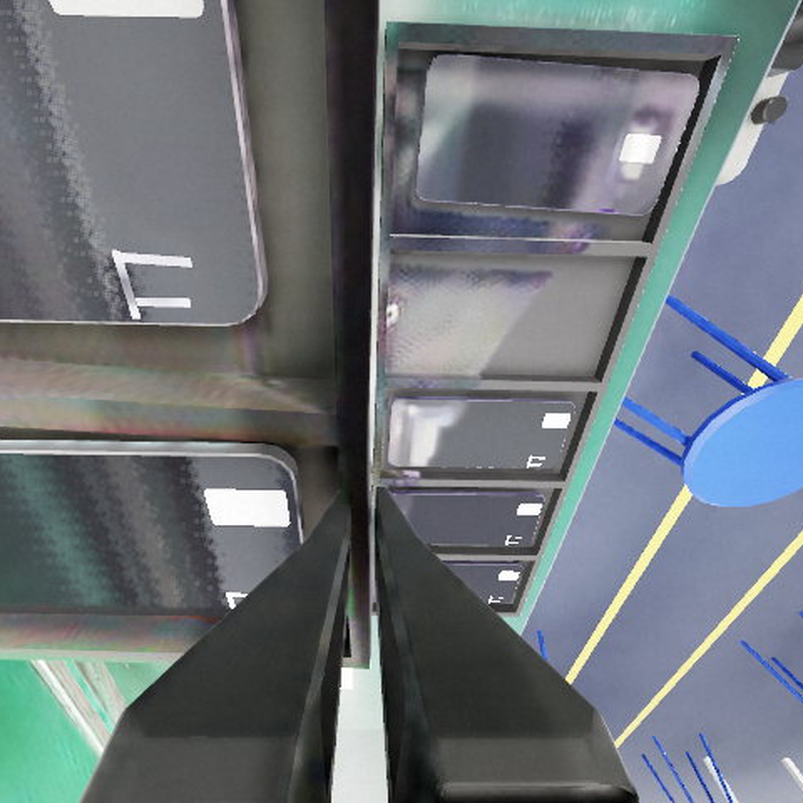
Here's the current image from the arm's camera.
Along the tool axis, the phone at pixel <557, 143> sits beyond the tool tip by 7.7 inches.
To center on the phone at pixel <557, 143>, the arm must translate right.
